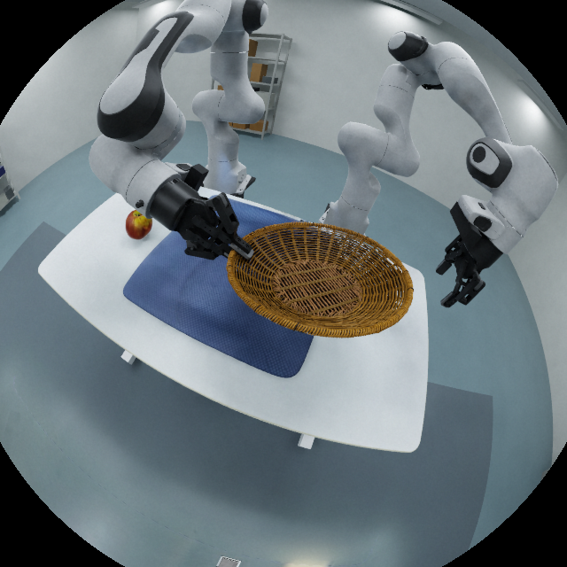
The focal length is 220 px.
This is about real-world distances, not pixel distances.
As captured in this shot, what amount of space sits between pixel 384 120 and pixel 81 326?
5.883 feet

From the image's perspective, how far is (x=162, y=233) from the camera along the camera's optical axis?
0.532 m

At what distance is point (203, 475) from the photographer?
2.406ft

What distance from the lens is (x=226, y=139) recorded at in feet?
2.008

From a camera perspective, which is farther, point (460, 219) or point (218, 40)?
point (218, 40)

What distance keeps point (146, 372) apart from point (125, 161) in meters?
1.089

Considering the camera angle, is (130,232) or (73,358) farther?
(73,358)

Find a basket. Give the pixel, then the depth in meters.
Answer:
(306, 294), 0.337 meters

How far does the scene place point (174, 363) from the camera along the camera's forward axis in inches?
14.11

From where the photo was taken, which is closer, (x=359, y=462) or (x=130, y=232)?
(x=130, y=232)

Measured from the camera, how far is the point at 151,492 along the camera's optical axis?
0.601 meters

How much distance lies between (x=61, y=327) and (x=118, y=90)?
5.145 feet

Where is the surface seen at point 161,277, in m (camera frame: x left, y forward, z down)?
(0.271, 0.449, -0.013)

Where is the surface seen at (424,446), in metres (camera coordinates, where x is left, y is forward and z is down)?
(-0.891, 0.944, 1.031)

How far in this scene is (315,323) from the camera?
270mm

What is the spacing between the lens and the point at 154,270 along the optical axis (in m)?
0.455

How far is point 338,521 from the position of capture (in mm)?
657

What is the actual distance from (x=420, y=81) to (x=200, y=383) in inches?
35.54
